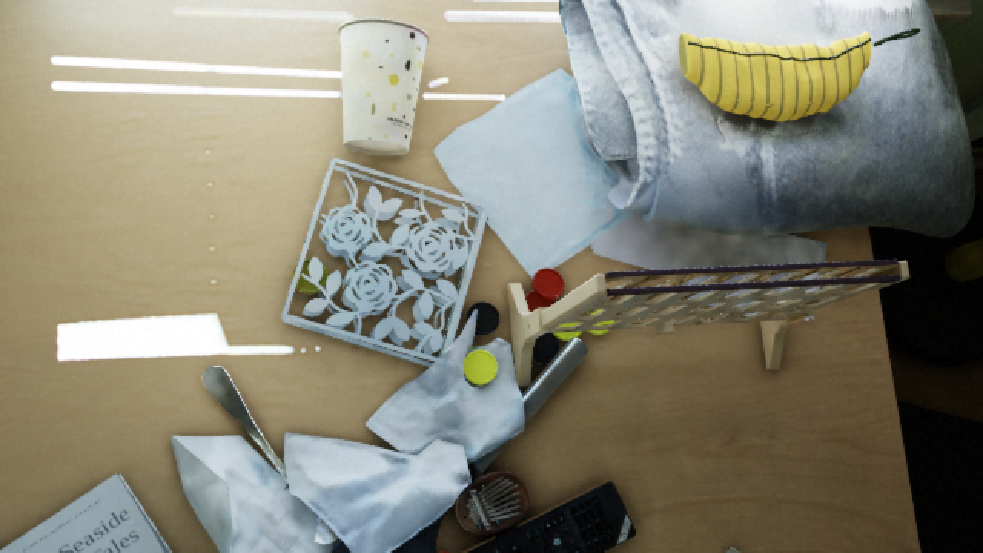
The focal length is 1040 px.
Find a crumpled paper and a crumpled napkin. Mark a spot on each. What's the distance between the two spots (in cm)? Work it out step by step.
Crumpled paper: at (413, 423), depth ≈ 94.8 cm
Crumpled napkin: at (354, 500), depth ≈ 90.2 cm
Offset in the image plane ≈ 7.7 cm
Depth offset = 94.8 − 90.2 = 4.6 cm
Total distance = √(offset in the image plane² + depth offset²) = √(7.7² + 4.6²) = 9.0 cm
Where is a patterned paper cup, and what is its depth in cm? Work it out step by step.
Position in the image: (370, 48)
Edge pixels: (383, 18), (383, 155)
Apparent size = 155 − 18 = 137 px
Actual size ≈ 13.1 cm
Distance = focal length × actual size ÷ apparent size = 1040 × 13.1 ÷ 137 = 99.4 cm
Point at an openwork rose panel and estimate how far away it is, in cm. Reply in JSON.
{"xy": [332, 283], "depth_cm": 93.3}
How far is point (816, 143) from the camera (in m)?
1.00
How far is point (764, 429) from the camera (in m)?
1.03
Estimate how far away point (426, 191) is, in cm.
100.4
